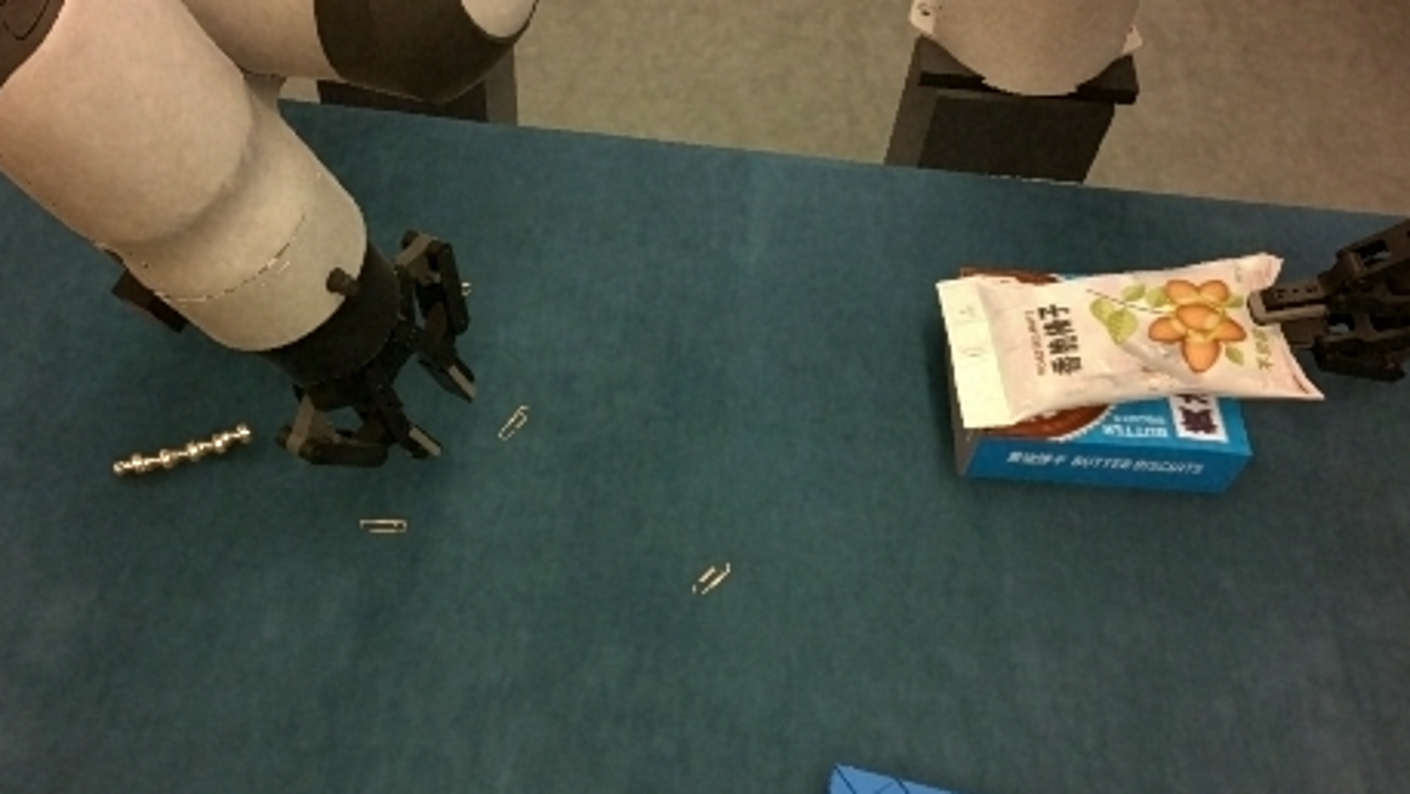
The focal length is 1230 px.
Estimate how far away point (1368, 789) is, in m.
0.660
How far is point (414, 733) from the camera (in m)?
0.654
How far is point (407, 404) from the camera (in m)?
0.773
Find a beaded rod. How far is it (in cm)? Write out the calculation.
Location: (136, 463)
Edges: (115, 470), (248, 434)
Size in the image = √((248 - 115)² + (470 - 434)²) = 138 px
True size ≈ 7.9 cm
Distance from the camera = focal length × true size / size in the image = 1230 × 7.9 / 138 = 70.4 cm
